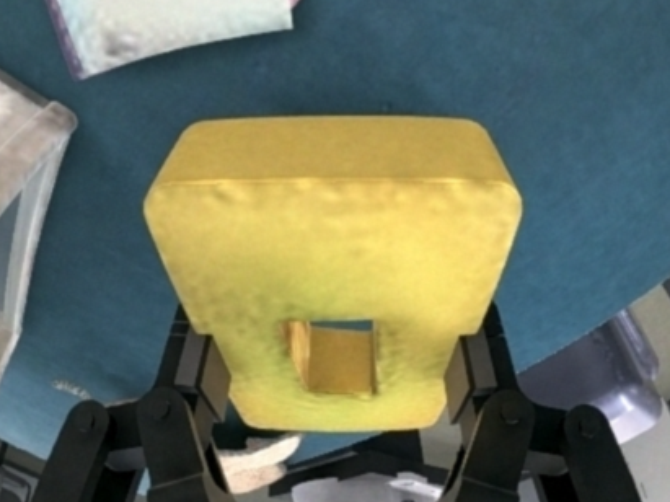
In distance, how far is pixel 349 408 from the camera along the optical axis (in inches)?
5.09

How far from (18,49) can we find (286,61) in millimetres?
113

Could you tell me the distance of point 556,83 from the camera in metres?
0.14

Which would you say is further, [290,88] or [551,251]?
[551,251]

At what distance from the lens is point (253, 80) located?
0.472ft

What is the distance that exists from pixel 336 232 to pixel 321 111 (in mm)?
93

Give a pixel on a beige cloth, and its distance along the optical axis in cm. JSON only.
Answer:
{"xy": [238, 475], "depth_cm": 38.2}

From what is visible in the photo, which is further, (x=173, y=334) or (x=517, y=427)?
(x=173, y=334)

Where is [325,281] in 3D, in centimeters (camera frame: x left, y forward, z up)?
(0.2, 8.4, -0.6)

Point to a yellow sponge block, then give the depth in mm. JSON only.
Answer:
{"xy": [266, 209], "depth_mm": 71}

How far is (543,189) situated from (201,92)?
6.20 inches

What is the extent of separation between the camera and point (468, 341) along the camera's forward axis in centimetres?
9.7

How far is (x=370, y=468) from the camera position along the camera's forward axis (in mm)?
404

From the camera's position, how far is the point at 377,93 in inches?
5.87

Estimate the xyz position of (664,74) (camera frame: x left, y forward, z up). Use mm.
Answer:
(-148, 137, 76)

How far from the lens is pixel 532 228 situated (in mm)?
200

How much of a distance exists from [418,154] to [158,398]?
2.92 inches

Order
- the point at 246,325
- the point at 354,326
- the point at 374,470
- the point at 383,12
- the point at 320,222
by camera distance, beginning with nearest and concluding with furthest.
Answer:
the point at 320,222 < the point at 246,325 < the point at 383,12 < the point at 354,326 < the point at 374,470

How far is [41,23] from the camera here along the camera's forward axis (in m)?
0.12
